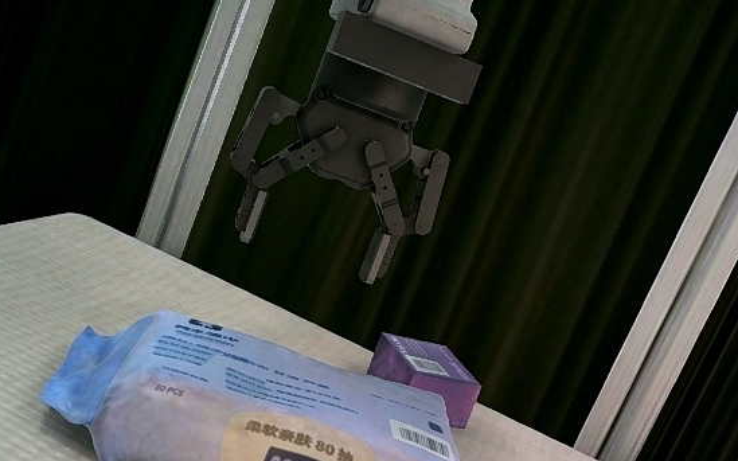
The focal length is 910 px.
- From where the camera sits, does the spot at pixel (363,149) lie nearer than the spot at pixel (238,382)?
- no
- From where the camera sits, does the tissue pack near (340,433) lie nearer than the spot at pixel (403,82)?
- yes
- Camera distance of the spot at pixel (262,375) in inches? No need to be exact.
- about 21 inches
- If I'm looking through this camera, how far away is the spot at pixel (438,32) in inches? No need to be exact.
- about 21 inches
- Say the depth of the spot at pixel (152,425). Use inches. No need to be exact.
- about 19 inches
